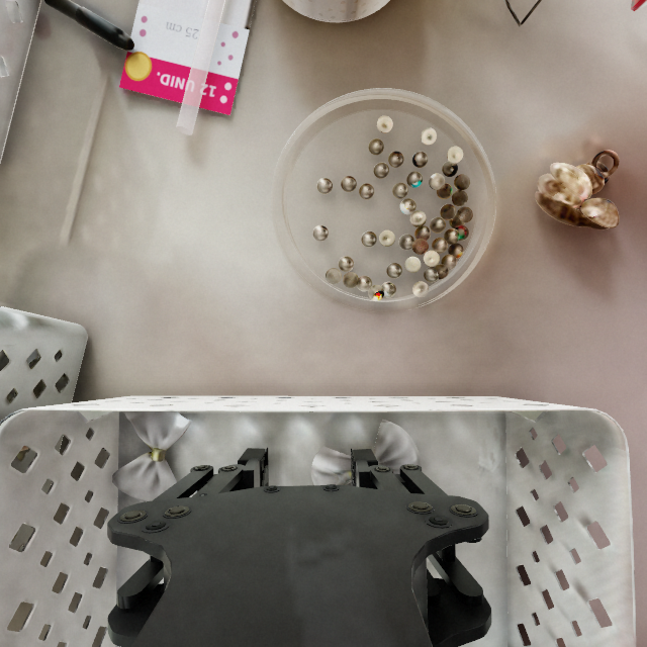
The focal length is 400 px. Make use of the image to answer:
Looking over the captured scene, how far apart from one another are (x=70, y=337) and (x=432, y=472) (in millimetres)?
162

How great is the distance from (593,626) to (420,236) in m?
0.149

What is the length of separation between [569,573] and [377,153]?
0.580 ft

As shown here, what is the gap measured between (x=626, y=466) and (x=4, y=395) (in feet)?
0.626

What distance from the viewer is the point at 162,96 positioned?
0.180 m

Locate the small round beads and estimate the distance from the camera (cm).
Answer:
[462, 232], 17.6 cm

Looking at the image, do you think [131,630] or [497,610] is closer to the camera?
[131,630]

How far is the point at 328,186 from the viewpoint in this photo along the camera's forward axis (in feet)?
0.577

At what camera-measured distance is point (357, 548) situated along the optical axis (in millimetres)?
80

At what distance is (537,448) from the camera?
0.155 m

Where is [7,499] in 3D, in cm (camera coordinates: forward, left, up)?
(11.8, 9.2, -5.2)

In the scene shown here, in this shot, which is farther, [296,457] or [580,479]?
[296,457]

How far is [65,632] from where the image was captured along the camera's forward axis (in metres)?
0.142

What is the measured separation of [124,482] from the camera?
16.9cm

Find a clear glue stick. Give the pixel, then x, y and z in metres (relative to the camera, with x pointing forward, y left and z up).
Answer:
[212,7], at (0.174, 0.048, 0.136)

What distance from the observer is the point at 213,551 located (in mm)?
80

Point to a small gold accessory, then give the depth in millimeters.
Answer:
(573, 211), 173 millimeters

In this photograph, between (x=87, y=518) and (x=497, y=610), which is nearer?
(x=87, y=518)

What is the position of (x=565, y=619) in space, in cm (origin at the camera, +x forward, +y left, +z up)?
(14.0, -8.4, -10.3)

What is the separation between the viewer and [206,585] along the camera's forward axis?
6.9 centimetres
